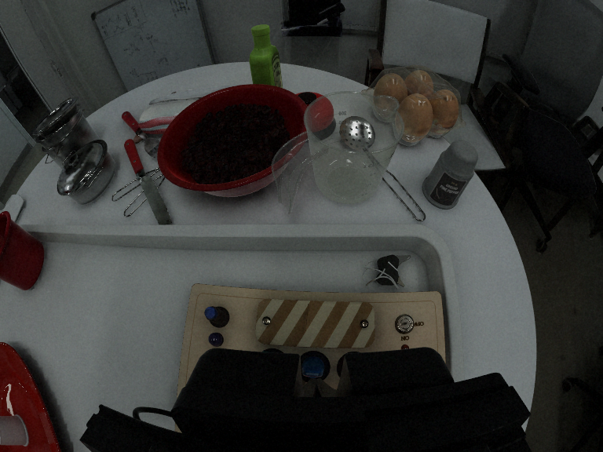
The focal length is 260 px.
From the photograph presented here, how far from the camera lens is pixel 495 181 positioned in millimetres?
1156

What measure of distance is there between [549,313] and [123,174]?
62.42 inches

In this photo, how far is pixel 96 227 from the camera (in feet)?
0.74

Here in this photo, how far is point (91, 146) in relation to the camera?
0.27 m

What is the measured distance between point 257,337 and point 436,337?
128 mm

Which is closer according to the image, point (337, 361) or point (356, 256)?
point (337, 361)

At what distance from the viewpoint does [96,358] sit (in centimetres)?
18.2

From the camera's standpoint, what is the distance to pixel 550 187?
0.63 m

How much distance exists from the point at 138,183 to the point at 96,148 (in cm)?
8.5

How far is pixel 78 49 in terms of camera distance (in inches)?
32.22

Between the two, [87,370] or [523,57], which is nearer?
[87,370]

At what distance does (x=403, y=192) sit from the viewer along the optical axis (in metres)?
0.26

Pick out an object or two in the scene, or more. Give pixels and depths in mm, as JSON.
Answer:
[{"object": "grey shaker", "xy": [444, 197], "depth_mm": 236}, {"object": "clear measuring cup", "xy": [347, 133], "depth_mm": 255}, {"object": "office chair", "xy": [551, 82], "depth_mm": 619}]

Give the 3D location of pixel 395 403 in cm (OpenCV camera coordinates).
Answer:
(1.4, 2.7, 3.2)

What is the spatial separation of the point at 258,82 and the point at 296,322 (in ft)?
0.93

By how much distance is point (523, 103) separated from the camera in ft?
1.78

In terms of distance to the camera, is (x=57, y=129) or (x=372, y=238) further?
(x=57, y=129)

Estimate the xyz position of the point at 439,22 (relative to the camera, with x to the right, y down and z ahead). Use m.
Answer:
(0.529, -0.782, 0.690)
